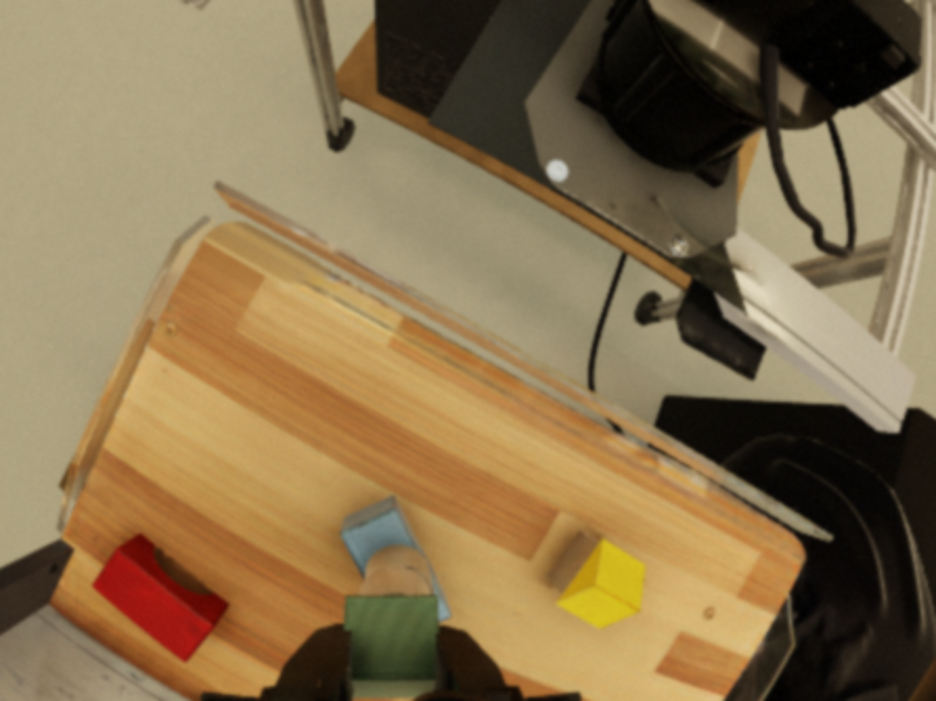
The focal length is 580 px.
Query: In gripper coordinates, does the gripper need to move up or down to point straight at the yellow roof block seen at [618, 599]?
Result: down
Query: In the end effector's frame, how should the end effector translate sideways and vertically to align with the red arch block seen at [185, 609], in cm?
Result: 9.7cm left; 2.3cm down
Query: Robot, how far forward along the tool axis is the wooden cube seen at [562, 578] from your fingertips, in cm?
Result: roughly 9.0cm
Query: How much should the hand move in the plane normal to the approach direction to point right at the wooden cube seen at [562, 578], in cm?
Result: 8.2cm right; 1.0cm down
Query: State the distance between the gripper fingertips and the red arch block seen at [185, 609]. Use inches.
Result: roughly 5.0in
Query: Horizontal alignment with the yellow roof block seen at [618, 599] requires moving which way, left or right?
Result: right
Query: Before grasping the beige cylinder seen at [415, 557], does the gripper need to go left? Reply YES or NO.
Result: NO
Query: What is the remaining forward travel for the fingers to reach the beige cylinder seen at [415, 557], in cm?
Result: roughly 6.5cm
